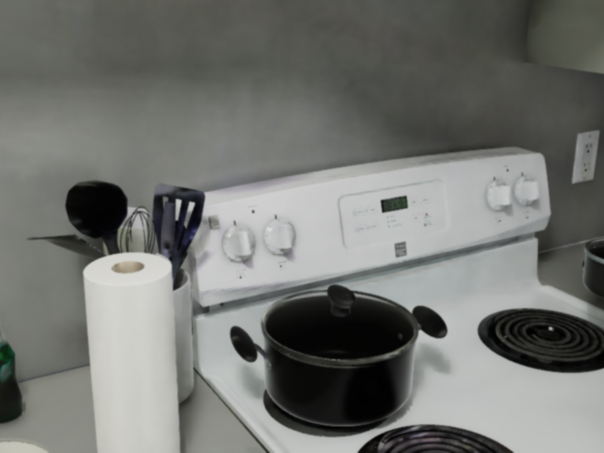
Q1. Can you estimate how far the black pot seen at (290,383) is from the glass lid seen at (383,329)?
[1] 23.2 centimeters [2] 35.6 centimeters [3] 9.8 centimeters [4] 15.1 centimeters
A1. [4] 15.1 centimeters

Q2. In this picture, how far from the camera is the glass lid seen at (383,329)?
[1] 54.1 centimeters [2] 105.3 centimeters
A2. [2] 105.3 centimeters

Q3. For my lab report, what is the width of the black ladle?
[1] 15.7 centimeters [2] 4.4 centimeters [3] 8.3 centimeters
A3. [3] 8.3 centimeters

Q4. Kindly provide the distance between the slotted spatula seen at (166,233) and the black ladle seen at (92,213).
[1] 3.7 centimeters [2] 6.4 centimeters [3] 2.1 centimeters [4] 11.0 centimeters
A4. [4] 11.0 centimeters

